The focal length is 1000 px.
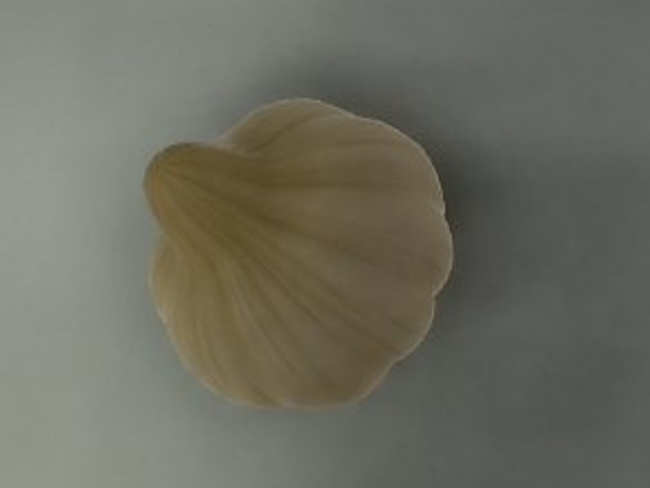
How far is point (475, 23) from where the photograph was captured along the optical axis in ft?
0.527

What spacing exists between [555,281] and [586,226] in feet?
0.036

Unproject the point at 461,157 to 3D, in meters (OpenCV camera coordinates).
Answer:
(0.023, -0.014, 0.167)

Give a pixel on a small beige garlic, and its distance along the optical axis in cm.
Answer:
[321, 268], 12.7 cm

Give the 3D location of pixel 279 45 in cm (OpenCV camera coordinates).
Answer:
(-0.7, -3.2, 16.1)

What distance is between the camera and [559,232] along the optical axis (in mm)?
171

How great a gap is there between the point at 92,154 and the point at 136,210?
1.2 cm

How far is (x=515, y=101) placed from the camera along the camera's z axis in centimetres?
16.4

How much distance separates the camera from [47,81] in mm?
161

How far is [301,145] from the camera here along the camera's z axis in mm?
133

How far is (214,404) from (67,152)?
51 millimetres

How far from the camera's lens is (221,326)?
133 millimetres

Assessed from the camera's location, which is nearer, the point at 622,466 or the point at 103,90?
the point at 103,90

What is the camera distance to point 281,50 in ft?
0.528

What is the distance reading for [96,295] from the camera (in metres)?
0.171

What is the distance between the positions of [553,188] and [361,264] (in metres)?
0.054
